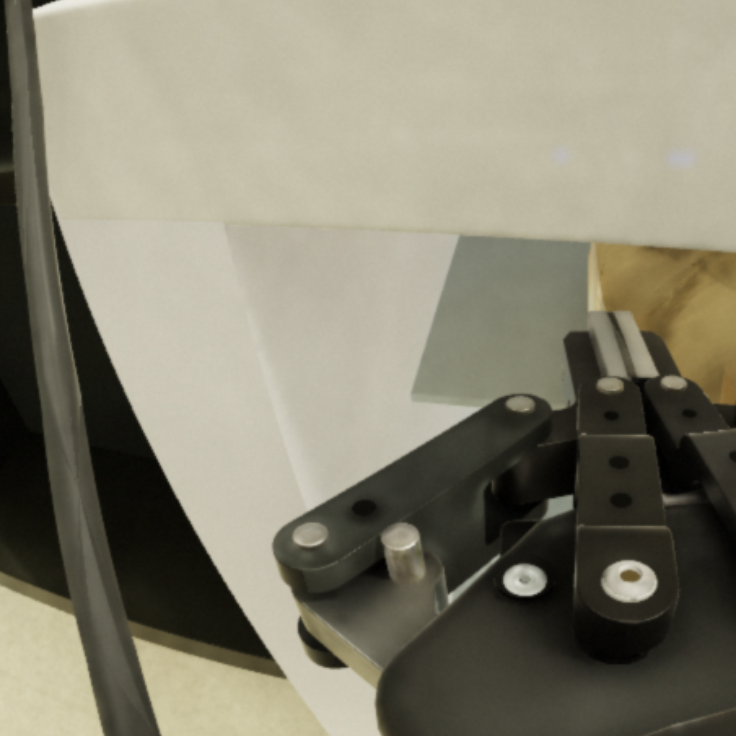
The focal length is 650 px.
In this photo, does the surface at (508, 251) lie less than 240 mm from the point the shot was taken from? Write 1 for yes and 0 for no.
0

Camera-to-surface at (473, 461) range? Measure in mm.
105 mm

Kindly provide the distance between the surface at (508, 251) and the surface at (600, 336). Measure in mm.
186 mm

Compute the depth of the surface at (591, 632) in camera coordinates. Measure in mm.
66 mm

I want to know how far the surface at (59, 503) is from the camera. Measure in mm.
51 mm

